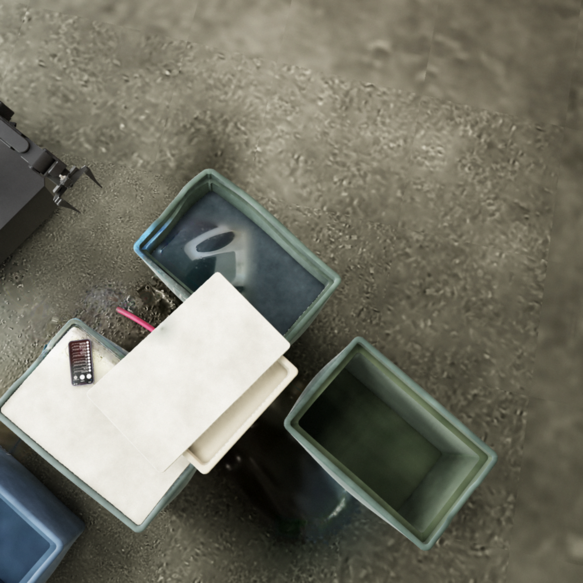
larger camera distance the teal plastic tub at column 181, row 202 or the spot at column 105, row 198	spot at column 105, row 198
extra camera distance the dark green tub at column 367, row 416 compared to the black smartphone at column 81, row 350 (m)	0.44
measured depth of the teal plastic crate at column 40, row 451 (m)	2.09
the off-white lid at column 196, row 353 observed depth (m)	2.09
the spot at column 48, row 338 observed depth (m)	2.60
